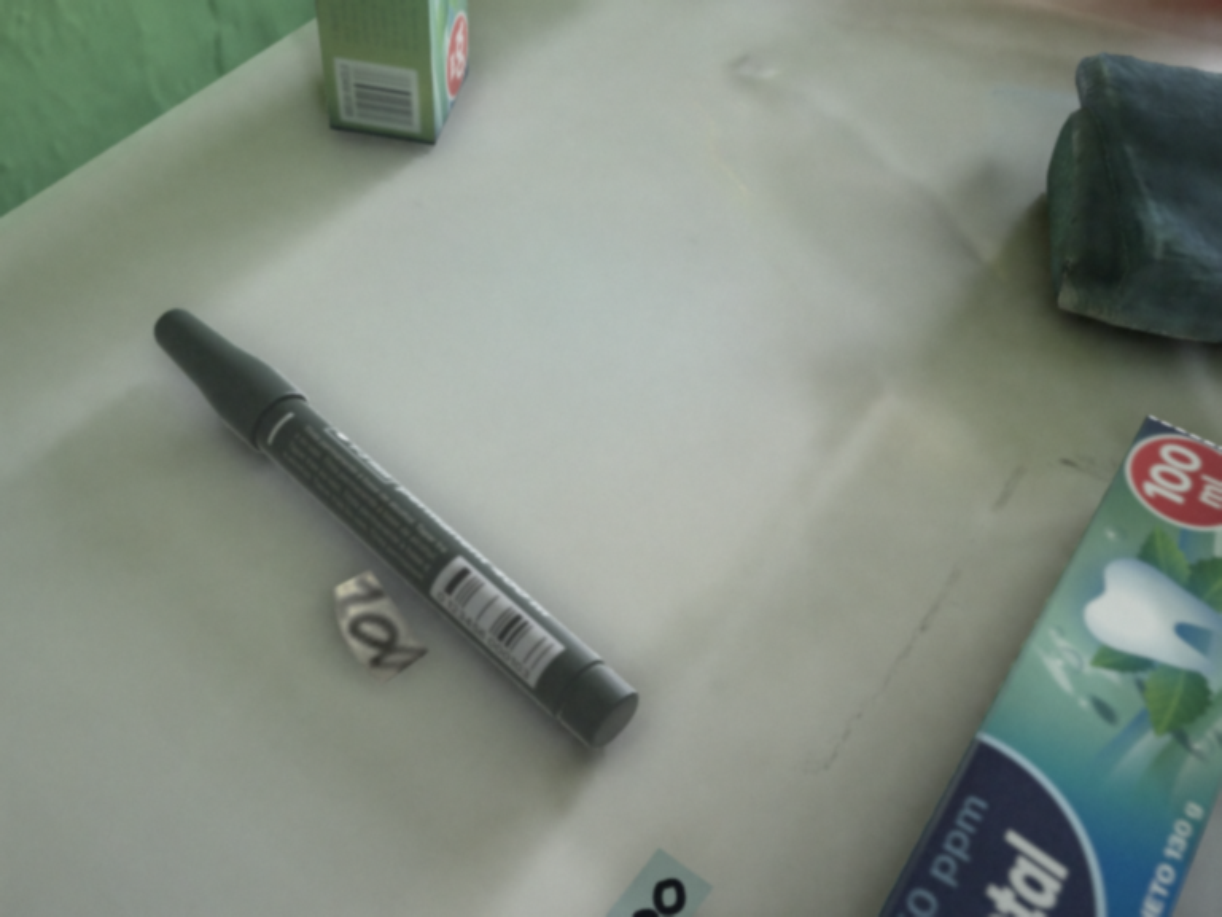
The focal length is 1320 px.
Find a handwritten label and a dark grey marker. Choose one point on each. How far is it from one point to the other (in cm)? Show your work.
Handwritten label: at (355, 600), depth ≈ 27.6 cm
Dark grey marker: at (471, 607), depth ≈ 26.7 cm
Gap across the image ≈ 2.5 cm
Depth gap = 27.6 - 26.7 = 0.9 cm
Total distance = √(gap across the image² + depth gap²) = √(2.5² + 0.9²) = 2.7 cm
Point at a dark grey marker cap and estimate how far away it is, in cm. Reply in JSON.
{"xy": [242, 376], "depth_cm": 30.1}
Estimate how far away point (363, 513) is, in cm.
28.2
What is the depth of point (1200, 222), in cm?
33.7
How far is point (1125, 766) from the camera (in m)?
0.228
